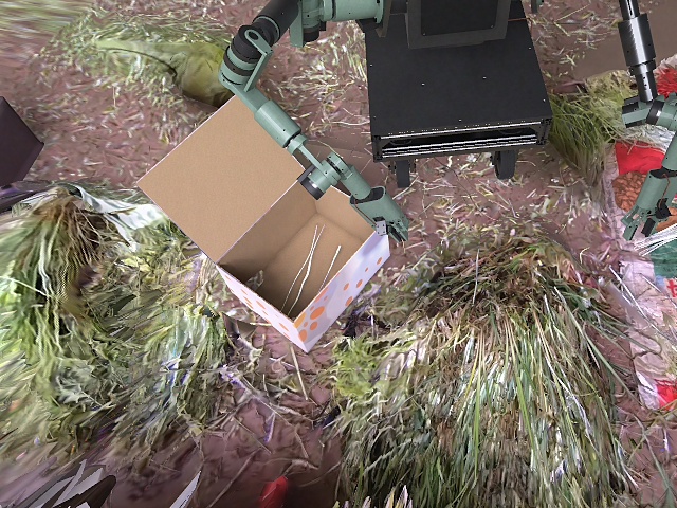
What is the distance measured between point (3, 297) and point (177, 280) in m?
0.498

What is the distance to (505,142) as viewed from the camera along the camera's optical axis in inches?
69.89

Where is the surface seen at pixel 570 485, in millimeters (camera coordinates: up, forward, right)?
(-541, 1362, 543)

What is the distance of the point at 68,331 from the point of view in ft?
5.579

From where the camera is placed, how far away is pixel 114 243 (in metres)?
1.927

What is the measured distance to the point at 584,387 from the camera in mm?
1515

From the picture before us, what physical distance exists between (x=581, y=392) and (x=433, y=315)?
0.432 metres

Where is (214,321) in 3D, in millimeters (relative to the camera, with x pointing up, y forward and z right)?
(-213, 1848, -394)

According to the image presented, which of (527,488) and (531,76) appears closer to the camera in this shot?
(527,488)

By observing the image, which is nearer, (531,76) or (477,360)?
(477,360)

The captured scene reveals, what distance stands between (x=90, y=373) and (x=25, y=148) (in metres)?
1.075

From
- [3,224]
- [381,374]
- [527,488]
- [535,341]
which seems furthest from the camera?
[3,224]

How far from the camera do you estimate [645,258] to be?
71.70 inches

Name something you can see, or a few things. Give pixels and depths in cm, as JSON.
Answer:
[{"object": "open cardboard box", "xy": [216, 205], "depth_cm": 174.6}]

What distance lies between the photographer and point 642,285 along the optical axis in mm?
1782

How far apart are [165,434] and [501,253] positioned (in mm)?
1135

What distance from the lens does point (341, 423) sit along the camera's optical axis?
1651 millimetres

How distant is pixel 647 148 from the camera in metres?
2.032
